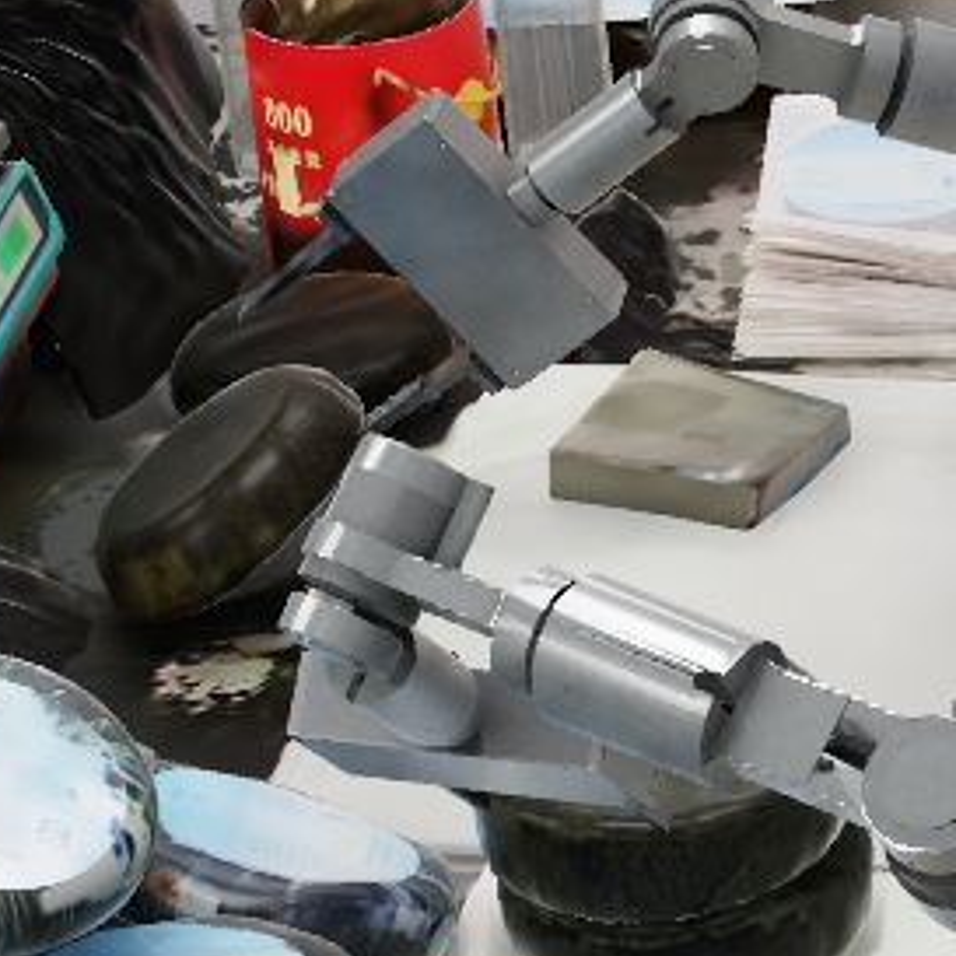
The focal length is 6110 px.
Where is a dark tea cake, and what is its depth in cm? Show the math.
Position in the image: (274, 467)
Edges: (109, 594), (342, 384)
Size in pixels = sqrt((342 - 109)^2 + (594 - 384)^2) = 314 px
Real size ≈ 18.9 cm
Distance = focal length * real size / size in pixels = 6110 * 18.9 / 314 = 367.8 cm
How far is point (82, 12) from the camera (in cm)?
428.7
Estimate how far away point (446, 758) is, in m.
2.980
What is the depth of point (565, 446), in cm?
372.1
